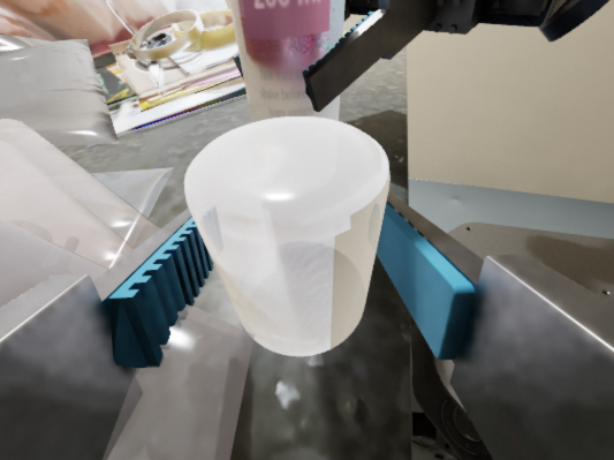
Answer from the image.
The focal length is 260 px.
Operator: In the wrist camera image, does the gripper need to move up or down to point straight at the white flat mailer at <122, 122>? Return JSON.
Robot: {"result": "up"}
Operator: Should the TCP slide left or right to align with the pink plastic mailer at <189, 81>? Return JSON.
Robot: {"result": "left"}
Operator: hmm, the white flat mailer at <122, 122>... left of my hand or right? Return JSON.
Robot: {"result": "left"}
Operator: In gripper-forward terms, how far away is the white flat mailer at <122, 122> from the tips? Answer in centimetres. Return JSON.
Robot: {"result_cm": 19.0}
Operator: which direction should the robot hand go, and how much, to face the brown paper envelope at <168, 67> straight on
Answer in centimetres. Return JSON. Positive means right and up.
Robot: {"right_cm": -15.3, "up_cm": 8.5}
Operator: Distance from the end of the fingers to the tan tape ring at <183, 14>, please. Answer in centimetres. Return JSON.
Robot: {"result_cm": 40.6}
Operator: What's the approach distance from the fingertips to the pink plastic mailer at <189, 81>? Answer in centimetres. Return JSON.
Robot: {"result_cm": 25.3}
